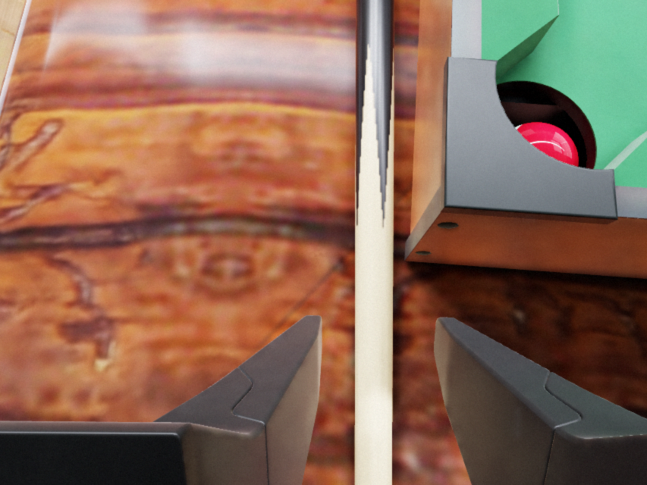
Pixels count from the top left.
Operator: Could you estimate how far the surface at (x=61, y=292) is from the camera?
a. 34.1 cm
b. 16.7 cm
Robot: b
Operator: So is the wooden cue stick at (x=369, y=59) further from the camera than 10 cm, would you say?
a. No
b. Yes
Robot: b
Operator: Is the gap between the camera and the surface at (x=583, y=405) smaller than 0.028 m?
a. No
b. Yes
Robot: a
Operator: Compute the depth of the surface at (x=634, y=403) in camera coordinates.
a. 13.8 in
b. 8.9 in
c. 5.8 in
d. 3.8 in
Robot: c
